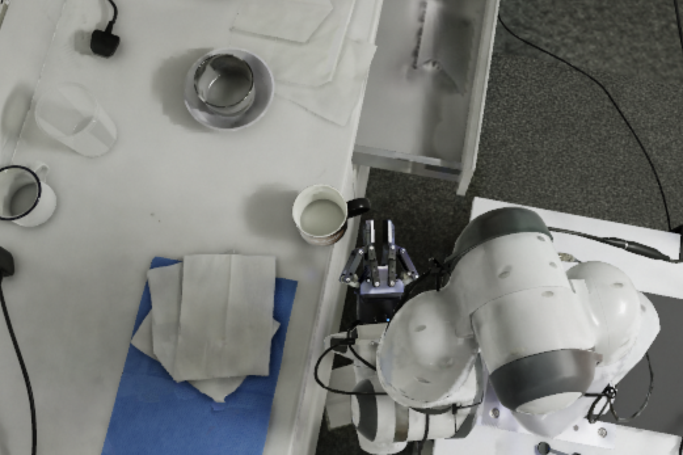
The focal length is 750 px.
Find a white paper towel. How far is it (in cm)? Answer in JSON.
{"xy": [218, 325], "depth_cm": 123.8}
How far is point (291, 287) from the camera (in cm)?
127.8
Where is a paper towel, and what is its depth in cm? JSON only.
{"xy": [317, 51], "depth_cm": 139.8}
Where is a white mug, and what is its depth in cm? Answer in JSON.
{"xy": [4, 190], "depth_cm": 126.2}
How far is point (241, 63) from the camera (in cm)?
131.9
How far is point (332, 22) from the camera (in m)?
1.414
